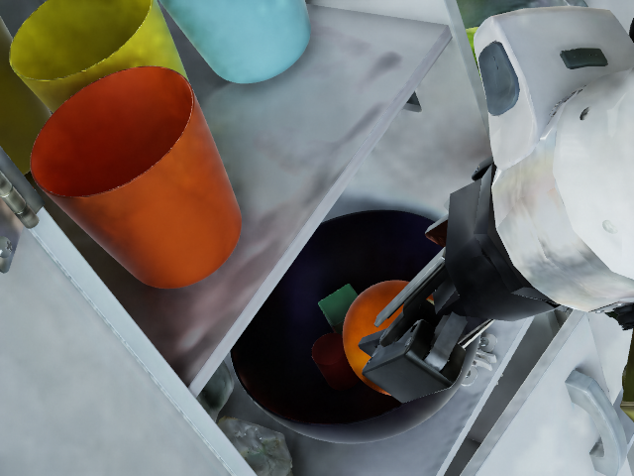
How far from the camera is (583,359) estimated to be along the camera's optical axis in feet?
2.446

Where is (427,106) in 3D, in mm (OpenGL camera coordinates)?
(65, 77, -638)

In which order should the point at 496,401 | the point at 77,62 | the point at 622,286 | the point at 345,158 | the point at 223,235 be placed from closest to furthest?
the point at 622,286 < the point at 223,235 < the point at 345,158 < the point at 77,62 < the point at 496,401

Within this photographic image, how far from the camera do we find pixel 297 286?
0.774 meters

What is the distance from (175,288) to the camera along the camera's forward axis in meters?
0.506

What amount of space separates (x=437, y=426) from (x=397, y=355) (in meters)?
0.208

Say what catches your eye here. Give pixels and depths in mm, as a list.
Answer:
- orange-red cup (135, 179): 442 mm

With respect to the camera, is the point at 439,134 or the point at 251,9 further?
the point at 439,134

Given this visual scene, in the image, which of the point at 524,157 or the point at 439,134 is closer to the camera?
the point at 524,157

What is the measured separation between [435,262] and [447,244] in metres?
0.029

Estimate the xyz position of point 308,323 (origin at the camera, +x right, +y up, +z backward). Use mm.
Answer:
(-6, -61, -776)

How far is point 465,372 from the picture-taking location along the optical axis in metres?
0.669

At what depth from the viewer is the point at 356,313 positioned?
688 millimetres

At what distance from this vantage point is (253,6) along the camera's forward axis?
54.4cm

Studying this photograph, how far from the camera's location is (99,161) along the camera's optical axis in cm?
51.4

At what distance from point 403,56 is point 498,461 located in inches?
11.02

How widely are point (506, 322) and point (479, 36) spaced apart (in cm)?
31.4

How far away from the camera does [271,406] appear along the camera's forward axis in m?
0.711
